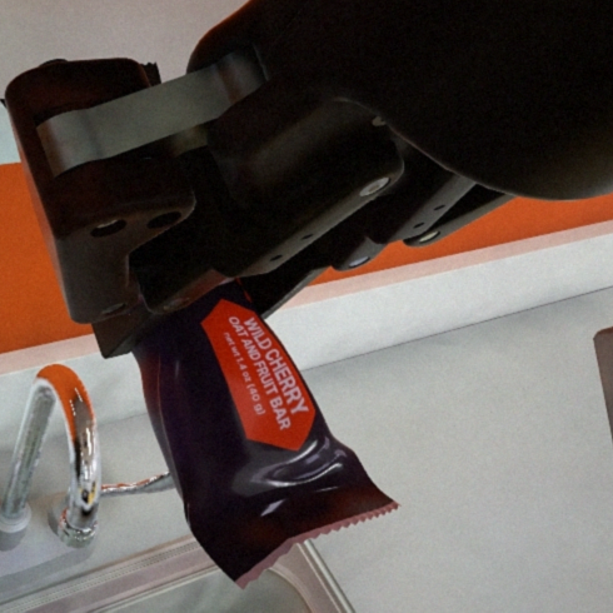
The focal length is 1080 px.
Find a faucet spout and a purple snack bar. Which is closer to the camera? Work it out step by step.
Faucet spout: pixel (74, 409), depth ≈ 61.1 cm
Purple snack bar: pixel (249, 388), depth ≈ 25.1 cm
Comparison: 25.1 < 61.1
Closer: purple snack bar
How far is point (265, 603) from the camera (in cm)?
88.0
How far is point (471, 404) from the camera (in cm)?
105.2
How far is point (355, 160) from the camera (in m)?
0.177
